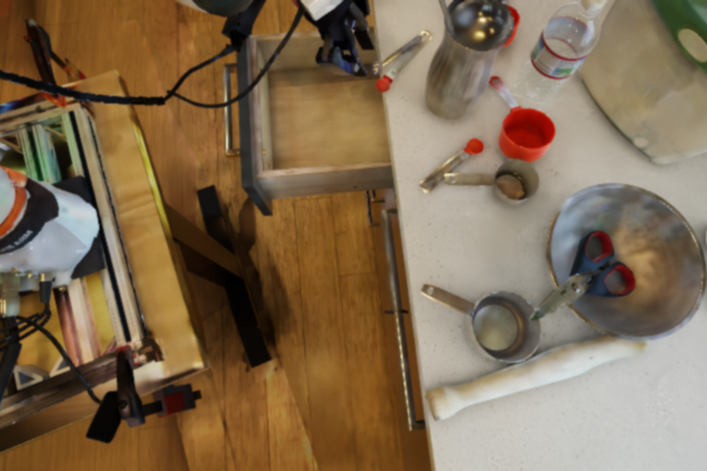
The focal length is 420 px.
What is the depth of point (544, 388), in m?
0.546
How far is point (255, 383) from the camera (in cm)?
139.7
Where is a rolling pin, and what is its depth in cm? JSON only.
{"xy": [606, 348], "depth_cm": 52.5}
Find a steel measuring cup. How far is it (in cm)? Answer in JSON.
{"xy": [508, 314], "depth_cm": 56.6}
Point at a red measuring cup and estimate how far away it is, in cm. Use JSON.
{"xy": [523, 137], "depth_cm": 62.3}
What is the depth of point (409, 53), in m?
0.657
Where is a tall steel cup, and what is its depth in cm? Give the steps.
Location: (450, 63)
Edge pixels: (434, 55), (491, 73)
Span in the image = sqrt((491 - 434)^2 + (73 - 55)^2) = 60 px
Physical span: about 7.8 cm
Distance from the camera = focal length * physical span / span in the image = 420 * 7.8 / 60 = 54.6 cm
